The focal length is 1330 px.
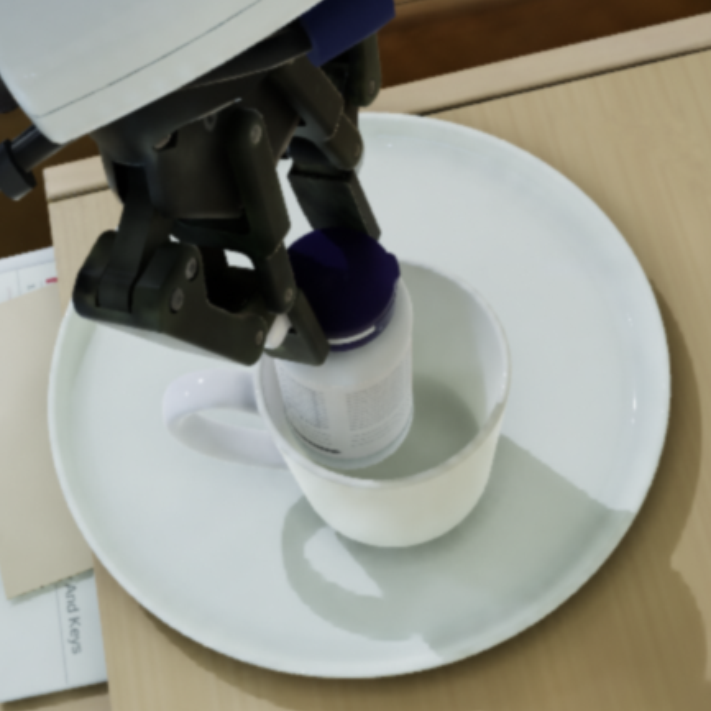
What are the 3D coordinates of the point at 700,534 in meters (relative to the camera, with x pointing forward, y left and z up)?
(0.548, -0.140, -0.073)

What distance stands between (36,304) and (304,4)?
449mm

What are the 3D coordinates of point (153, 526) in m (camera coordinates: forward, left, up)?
(0.560, 0.086, -0.073)

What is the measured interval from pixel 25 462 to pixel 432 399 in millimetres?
196

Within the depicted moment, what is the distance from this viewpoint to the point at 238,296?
1.226 ft

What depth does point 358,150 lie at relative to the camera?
1.319 ft

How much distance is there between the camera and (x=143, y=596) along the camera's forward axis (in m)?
0.53

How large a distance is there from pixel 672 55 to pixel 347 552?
287 millimetres

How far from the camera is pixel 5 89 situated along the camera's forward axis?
2.319 feet

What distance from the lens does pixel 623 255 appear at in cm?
58.6

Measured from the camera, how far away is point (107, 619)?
1.809 feet

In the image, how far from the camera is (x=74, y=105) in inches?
8.86

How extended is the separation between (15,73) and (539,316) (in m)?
0.40

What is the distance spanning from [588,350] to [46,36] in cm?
39.4

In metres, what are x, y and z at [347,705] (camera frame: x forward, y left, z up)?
(0.528, 0.003, -0.141)

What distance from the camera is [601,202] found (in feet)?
2.03

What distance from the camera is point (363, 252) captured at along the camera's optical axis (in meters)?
0.42
